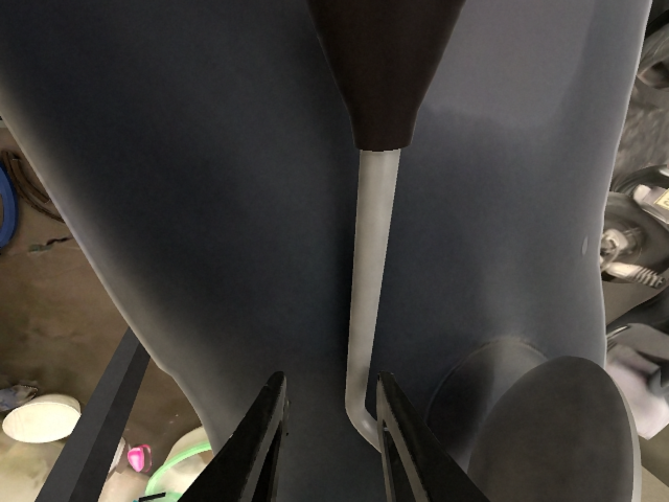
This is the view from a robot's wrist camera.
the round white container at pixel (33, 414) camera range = 0.79 m
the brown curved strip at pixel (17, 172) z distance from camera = 0.59 m
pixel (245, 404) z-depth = 0.13 m
